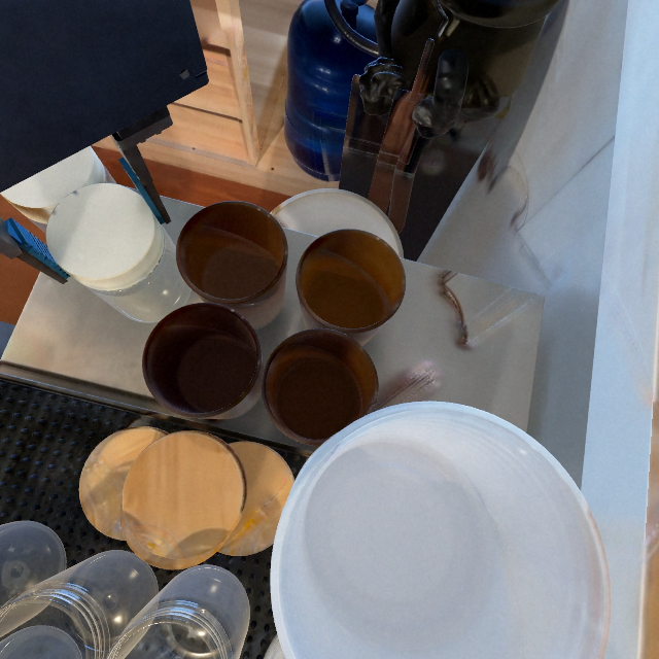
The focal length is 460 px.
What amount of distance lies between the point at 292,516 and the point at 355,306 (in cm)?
22.4

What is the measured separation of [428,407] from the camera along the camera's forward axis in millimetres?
174

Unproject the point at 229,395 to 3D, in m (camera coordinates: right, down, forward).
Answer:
(-0.076, 0.050, 0.348)

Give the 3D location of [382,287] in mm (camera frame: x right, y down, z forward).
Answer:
(39, -30, 335)

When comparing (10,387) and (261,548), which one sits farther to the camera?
(10,387)

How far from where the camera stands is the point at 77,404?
1.105 feet

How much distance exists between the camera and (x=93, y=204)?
0.878 feet

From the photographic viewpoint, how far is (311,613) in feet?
0.628

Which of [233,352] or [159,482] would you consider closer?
[159,482]

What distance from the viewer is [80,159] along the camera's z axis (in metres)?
0.289

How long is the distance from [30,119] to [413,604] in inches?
11.02

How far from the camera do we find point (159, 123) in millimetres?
200

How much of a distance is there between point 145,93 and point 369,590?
258mm

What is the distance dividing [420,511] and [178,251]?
8.30 inches

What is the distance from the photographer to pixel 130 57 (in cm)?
16.4

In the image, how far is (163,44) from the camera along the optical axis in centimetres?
16.8
